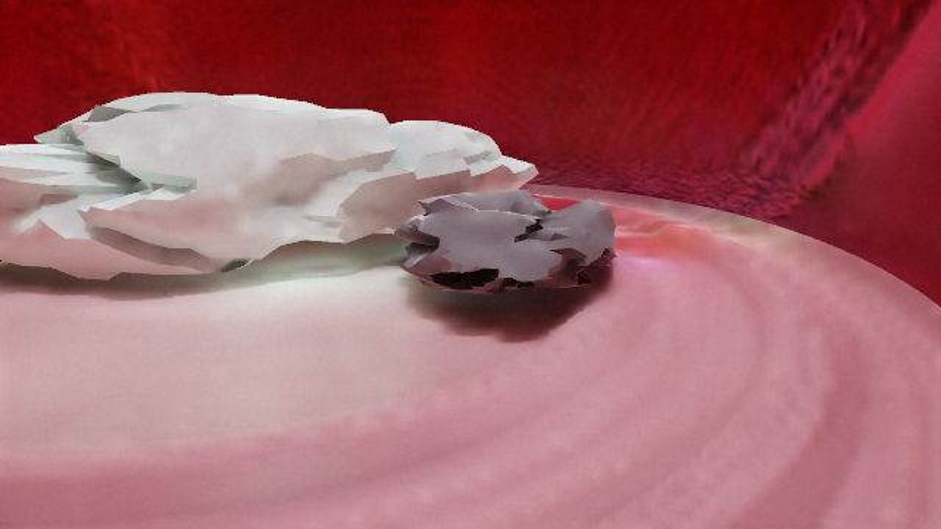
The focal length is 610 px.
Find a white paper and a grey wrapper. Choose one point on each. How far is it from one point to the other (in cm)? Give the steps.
White paper: at (118, 216), depth ≈ 11.3 cm
Grey wrapper: at (500, 256), depth ≈ 9.5 cm
Offset across the image ≈ 7.0 cm
Depth offset = 11.3 − 9.5 = 1.8 cm
Total distance = √(offset across the image² + depth offset²) = √(7.0² + 1.8²) = 7.2 cm
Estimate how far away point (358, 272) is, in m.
0.129
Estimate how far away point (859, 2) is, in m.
0.126
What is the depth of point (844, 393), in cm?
7.3
